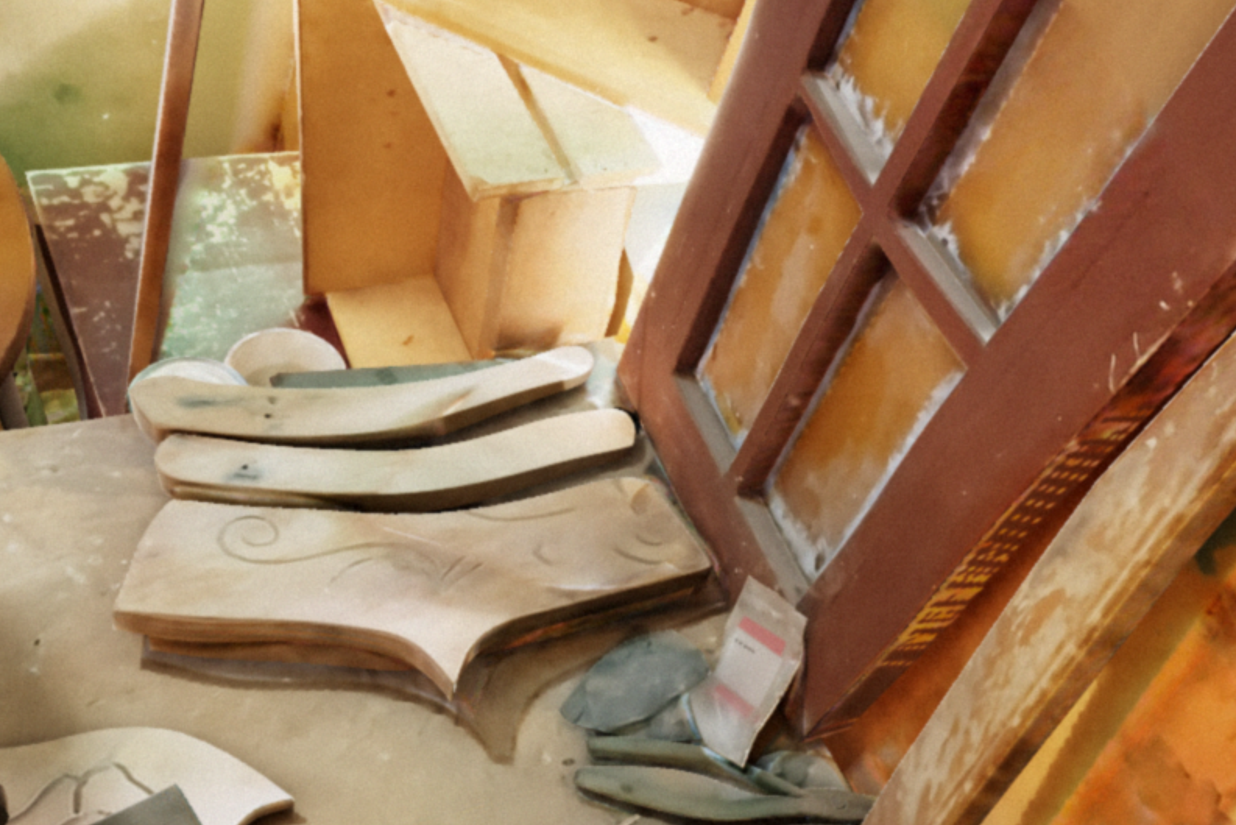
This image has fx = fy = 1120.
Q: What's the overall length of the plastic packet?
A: Approximately 11.4 cm.
